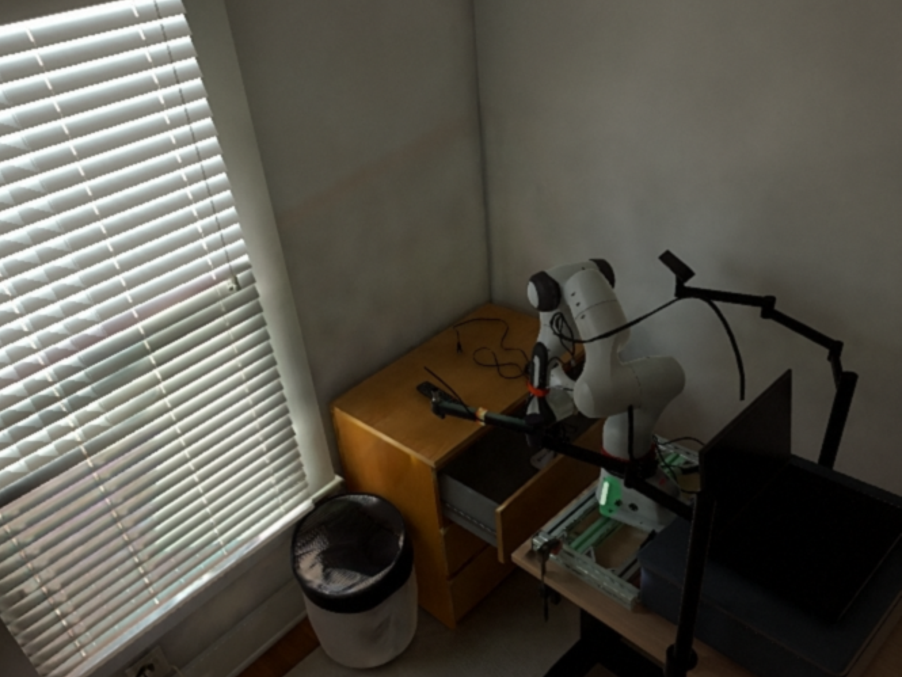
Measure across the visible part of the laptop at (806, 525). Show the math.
True size ≈ 37.5 cm
Edges: (720, 431), (862, 587)
Apparent size = √((862 − 720)² + (587 − 431)²) = 211 px
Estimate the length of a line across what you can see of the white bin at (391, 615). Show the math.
True size ≈ 36.6 cm
Edges: (318, 637), (416, 583)
Apparent size = √((416 − 318)² + (637 − 583)²) = 112 px
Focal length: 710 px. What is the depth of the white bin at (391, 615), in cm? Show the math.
Depth = focal length × true size / apparent size = 710 × 36.6 / 112 = 232.0 cm
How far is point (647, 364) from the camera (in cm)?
158.5
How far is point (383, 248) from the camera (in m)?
2.295
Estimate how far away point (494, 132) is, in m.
2.412
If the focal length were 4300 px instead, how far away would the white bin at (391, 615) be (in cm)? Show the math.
Depth = focal length × true size / apparent size = 4300 × 36.6 / 112 = 1405.2 cm
